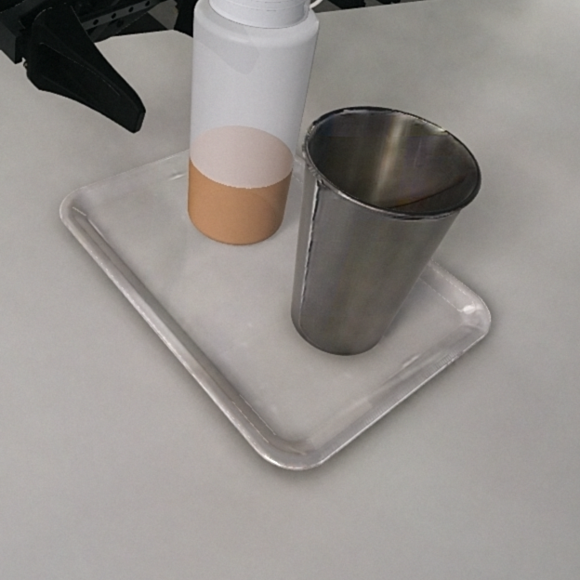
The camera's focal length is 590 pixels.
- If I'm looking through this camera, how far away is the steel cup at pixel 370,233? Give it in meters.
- 0.271 metres.
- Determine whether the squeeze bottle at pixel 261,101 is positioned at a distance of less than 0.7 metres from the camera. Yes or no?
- Yes.
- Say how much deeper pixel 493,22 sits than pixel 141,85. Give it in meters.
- 0.218 metres.
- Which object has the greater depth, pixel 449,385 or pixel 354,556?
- Pixel 449,385.
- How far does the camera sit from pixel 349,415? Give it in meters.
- 0.325 metres.
